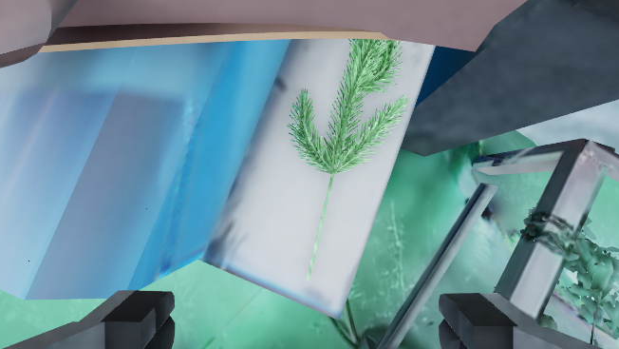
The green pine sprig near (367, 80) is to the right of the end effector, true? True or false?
true
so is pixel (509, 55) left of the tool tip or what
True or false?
false
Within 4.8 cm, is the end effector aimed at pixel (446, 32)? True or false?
false
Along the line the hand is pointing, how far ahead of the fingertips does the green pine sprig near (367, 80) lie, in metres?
The green pine sprig near (367, 80) is 0.176 m ahead.
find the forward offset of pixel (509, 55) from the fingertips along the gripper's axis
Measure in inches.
About 8.4 in along the axis.
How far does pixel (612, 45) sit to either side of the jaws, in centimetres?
Should be 24.1 cm right.
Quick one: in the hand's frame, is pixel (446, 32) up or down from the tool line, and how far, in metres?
In the end effector's frame, the vertical correction needed to align with pixel (446, 32) is 0.088 m up.
